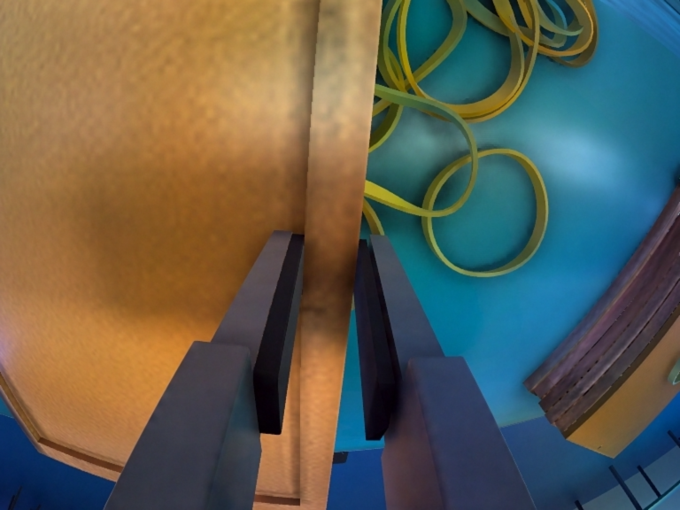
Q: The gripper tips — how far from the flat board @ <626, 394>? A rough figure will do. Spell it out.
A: twenty-five centimetres
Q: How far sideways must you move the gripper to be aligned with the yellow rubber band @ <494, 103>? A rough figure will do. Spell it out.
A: right seven centimetres
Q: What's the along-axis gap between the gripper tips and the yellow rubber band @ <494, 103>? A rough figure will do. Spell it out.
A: seven centimetres
